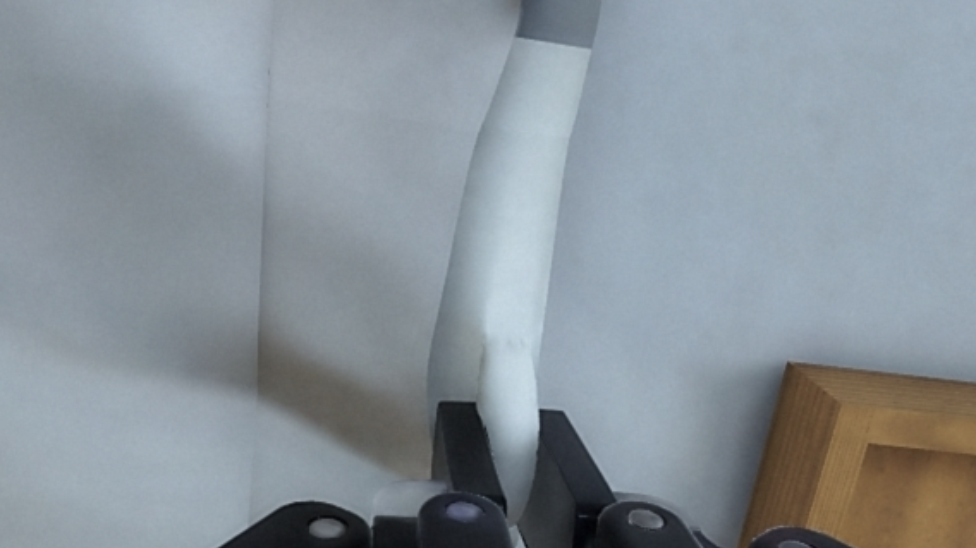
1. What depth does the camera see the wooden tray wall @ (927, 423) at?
20 centimetres
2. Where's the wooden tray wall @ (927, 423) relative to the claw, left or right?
Right
